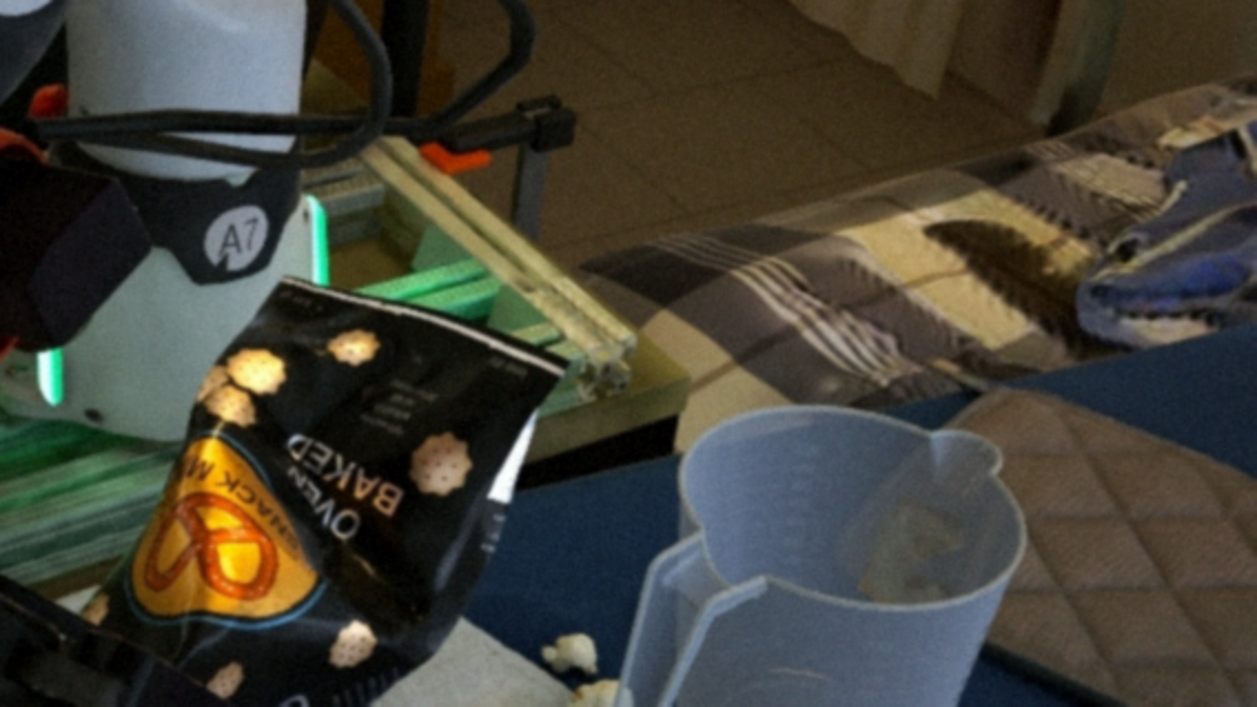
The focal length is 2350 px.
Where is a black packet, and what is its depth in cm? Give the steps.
Position in the image: (380, 555)
Edge pixels: (188, 418), (482, 576)
Apparent size = sqrt((482 - 188)^2 + (576 - 418)^2) = 334 px
Physical size ≈ 9.7 cm
Distance = focal length * physical size / apparent size = 2350 * 9.7 / 334 = 68.2 cm
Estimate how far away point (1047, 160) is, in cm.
175.9
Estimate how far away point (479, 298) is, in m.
1.322
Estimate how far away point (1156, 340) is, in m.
1.542
